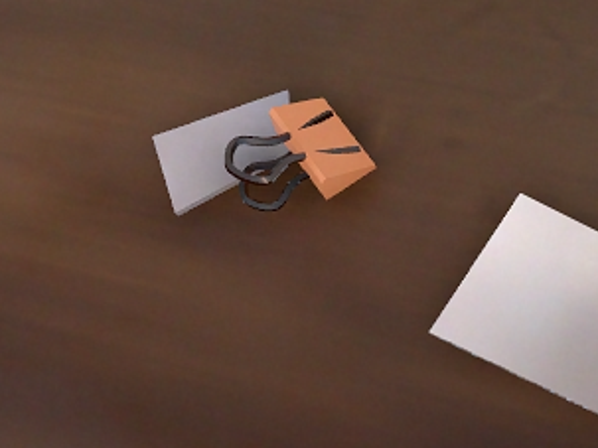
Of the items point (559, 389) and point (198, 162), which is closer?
point (559, 389)

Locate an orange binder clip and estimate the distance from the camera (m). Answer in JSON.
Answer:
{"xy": [338, 158], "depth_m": 0.173}

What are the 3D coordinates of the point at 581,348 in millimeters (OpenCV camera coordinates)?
(50, 22, 149)

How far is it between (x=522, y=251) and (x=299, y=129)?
0.163 feet

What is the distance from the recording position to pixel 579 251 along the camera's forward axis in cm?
15.6

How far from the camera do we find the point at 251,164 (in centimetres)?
17.9

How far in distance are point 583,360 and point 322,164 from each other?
0.061 m

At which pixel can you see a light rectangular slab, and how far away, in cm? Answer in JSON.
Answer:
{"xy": [523, 289], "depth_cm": 15.6}

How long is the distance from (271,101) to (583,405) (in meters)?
0.090

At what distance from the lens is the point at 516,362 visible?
0.151 metres

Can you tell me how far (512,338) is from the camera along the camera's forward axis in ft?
0.502

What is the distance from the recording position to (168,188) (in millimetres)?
186

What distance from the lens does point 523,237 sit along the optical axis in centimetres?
16.0

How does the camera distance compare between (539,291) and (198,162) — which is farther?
(198,162)

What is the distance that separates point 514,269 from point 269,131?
0.195ft

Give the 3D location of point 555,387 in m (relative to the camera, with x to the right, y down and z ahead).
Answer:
(0.045, 0.029, 0.147)

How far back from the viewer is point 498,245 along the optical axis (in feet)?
0.527

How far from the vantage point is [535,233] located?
159 millimetres
